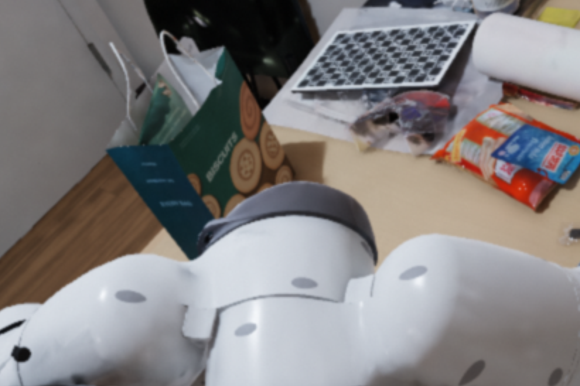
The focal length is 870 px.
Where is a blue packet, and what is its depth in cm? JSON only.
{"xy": [518, 144], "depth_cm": 130.7}
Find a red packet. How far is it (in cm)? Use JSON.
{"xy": [474, 135], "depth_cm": 134.5}
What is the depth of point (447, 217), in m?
1.296
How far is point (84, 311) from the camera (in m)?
0.527
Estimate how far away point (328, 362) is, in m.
0.506
